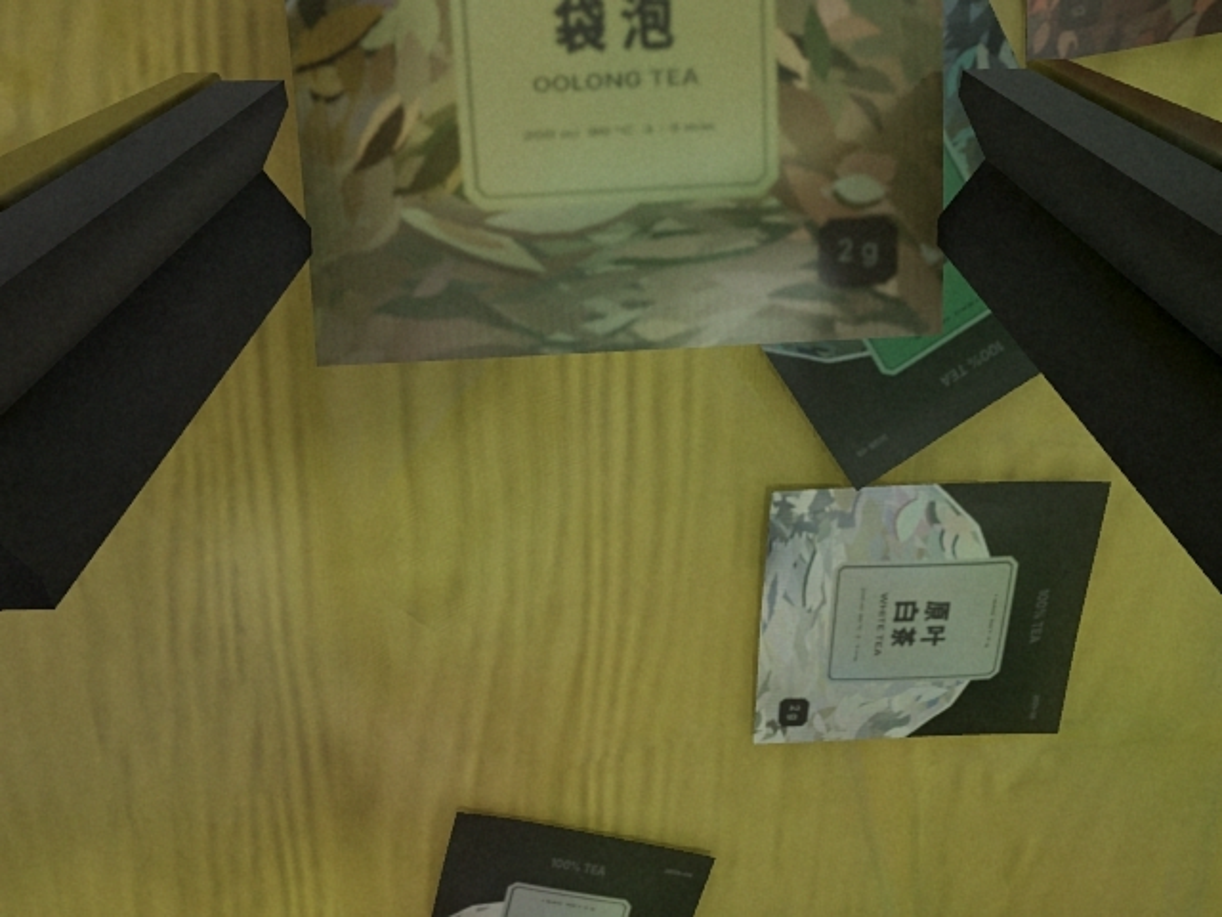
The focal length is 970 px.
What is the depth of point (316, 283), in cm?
11.9
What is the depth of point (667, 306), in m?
0.120
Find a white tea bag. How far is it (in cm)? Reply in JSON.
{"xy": [913, 589], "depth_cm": 25.2}
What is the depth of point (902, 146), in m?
0.117
